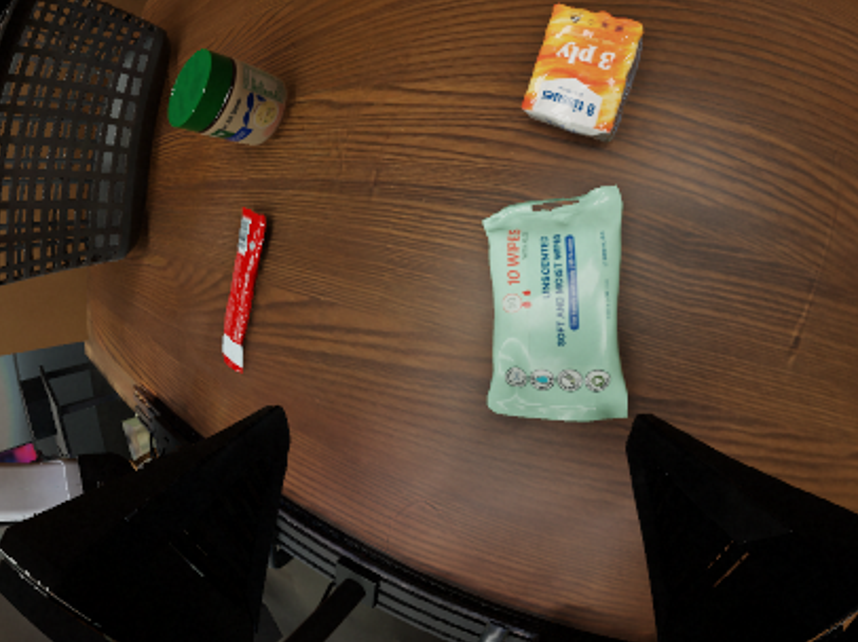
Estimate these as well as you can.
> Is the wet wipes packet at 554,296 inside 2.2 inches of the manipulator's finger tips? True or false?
false
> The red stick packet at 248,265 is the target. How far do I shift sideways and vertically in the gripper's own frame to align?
left by 7.0 inches / down by 0.7 inches
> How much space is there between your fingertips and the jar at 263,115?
approx. 11.2 inches
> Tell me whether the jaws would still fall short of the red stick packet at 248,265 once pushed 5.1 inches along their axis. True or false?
true
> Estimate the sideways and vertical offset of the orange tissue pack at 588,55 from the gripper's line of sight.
right by 2.6 inches / up by 4.9 inches
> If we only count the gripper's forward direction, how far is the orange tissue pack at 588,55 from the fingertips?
approx. 5.3 inches
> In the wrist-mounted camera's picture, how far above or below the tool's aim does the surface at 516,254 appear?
up by 0.5 inches
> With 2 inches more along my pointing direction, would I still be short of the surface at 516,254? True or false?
true
